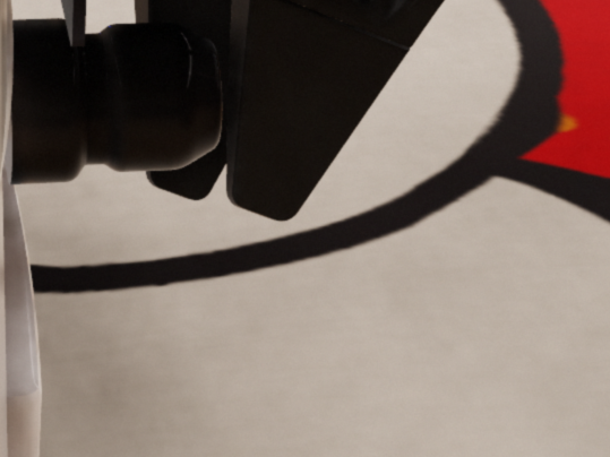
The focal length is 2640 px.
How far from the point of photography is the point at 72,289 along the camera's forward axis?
1.730ft

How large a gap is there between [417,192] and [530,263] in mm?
35

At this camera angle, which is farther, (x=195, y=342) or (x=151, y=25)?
(x=195, y=342)

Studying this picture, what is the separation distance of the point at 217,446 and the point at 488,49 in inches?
7.18

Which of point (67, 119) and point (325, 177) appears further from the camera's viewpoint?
point (325, 177)

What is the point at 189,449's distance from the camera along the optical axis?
0.479 m

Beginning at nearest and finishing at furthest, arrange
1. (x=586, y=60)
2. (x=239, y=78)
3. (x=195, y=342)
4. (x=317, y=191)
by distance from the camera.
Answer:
1. (x=239, y=78)
2. (x=195, y=342)
3. (x=317, y=191)
4. (x=586, y=60)

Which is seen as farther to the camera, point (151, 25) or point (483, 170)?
point (483, 170)

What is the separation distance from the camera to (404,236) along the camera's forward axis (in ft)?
1.806

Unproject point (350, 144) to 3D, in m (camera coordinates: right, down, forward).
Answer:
(0.010, -0.019, 0.585)

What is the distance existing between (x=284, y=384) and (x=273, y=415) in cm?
1.1

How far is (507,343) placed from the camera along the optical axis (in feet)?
1.695

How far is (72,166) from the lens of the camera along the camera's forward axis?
0.436 meters

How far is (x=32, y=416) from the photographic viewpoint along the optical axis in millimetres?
423

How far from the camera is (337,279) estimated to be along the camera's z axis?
0.533 metres

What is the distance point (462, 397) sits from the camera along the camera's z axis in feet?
1.637

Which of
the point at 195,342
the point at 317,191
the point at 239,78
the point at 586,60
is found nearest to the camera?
the point at 239,78

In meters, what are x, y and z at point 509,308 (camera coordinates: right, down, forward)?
(0.041, 0.016, 0.528)

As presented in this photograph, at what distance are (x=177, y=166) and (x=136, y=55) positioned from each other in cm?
2.1

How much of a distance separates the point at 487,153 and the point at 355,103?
6.61 inches

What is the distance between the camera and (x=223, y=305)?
52.2cm

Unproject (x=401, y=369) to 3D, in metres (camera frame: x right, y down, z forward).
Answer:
(0.018, 0.027, 0.506)
